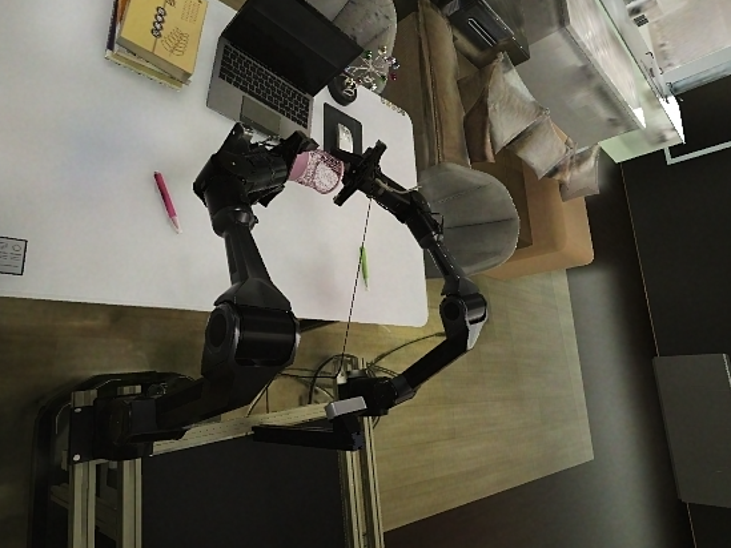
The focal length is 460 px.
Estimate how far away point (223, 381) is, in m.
0.514
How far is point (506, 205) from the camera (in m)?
1.767
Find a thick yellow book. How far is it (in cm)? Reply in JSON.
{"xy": [152, 9], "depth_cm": 90.7}
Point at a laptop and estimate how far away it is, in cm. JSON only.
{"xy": [292, 56], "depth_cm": 115.3}
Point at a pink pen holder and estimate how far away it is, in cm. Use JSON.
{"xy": [297, 176], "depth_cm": 87.0}
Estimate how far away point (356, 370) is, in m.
1.188
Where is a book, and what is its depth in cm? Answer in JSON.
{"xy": [140, 69], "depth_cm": 91.6}
